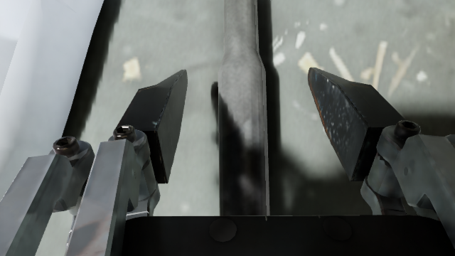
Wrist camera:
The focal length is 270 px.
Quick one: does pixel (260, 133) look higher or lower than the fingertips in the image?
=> lower
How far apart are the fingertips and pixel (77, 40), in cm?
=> 9.1 cm
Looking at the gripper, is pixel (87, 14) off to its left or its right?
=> left
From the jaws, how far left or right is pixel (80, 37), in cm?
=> left: 8.7 cm
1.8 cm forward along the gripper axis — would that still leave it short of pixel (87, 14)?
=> yep
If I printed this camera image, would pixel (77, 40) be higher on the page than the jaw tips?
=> yep
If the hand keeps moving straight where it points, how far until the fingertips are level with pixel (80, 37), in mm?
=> 25 mm
